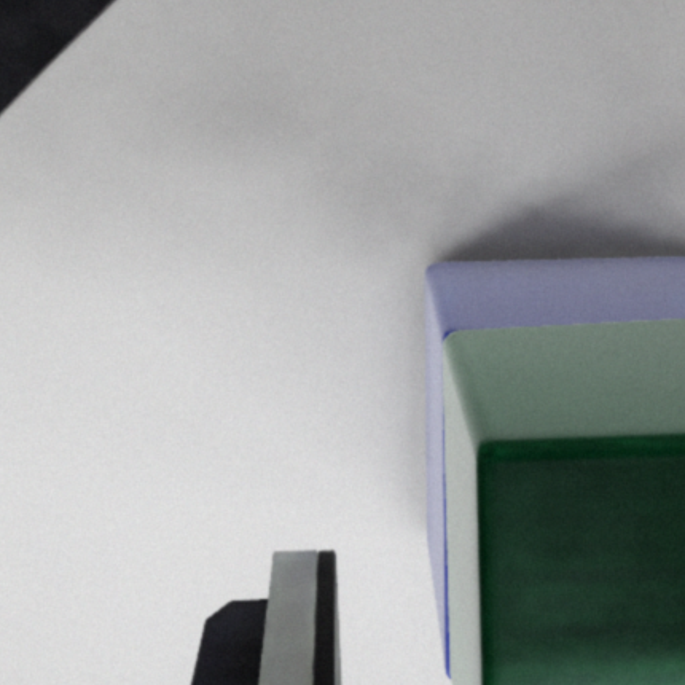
Input: Estimate the distance from the camera to pixel (325, 69).
1: 0.439 m 2: 0.221 m
Output: 2
Input: Report the depth value at pixel (410, 610).
1: 0.244 m 2: 0.454 m
Output: 1
Input: Which is further into the scene, pixel (642, 681) or pixel (123, 684)?
1: pixel (642, 681) 2: pixel (123, 684)
Output: 2
Input: Does pixel (432, 45) lie beyond 0.43 m of the camera?
1: Yes 2: No
Output: 2
